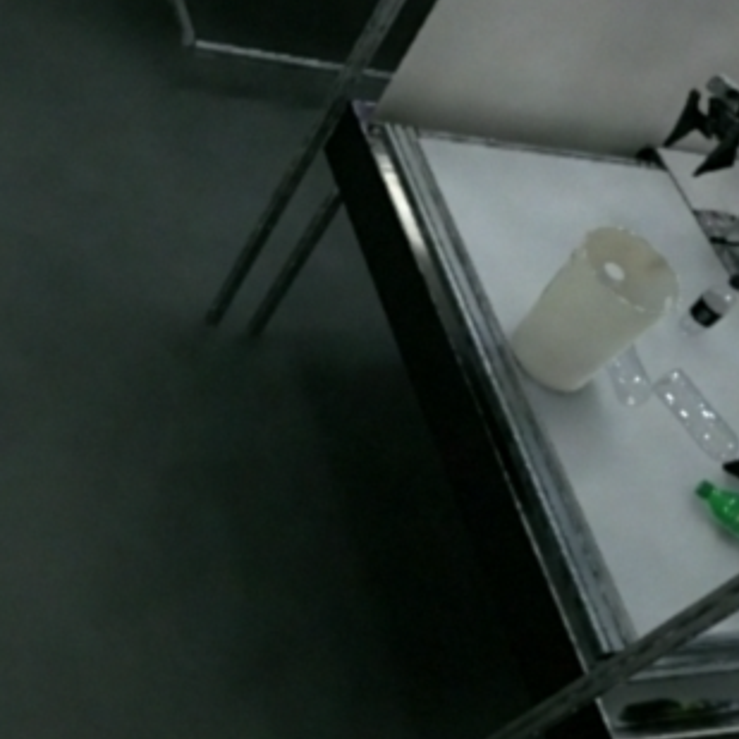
[request] Is it point (x=113, y=347) or the white bin seen at (x=565, y=319) that's farther from the camera?
[reply] Point (x=113, y=347).
[request] How far apart, point to point, are the clear plastic bottle seen at (x=704, y=426) and the white bin seen at (x=565, y=319)?
[reply] Approximately 36 cm.
[request] If I'm looking through this camera, how far away is the clear plastic bottle seen at (x=704, y=426)?
[reply] Approximately 212 cm.
